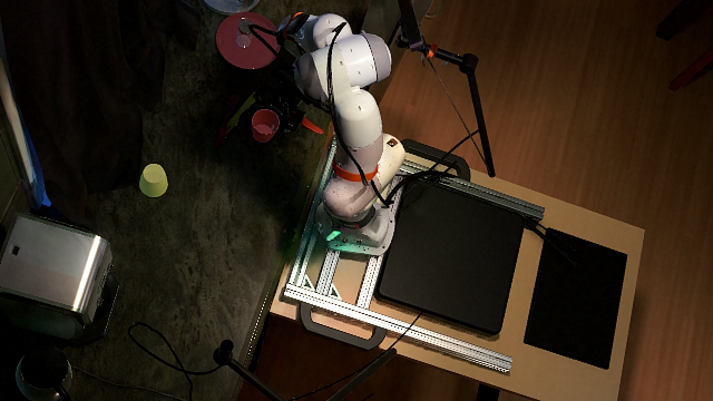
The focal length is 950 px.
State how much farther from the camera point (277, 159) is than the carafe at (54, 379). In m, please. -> About 0.47 metres.
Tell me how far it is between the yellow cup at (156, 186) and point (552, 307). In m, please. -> About 1.16 metres.
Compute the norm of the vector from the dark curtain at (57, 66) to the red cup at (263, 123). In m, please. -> About 0.77 metres.
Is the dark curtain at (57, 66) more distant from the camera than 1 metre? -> Yes.
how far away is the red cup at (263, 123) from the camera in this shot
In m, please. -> About 2.70 metres.
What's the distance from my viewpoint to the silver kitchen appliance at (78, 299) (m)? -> About 2.10 metres.
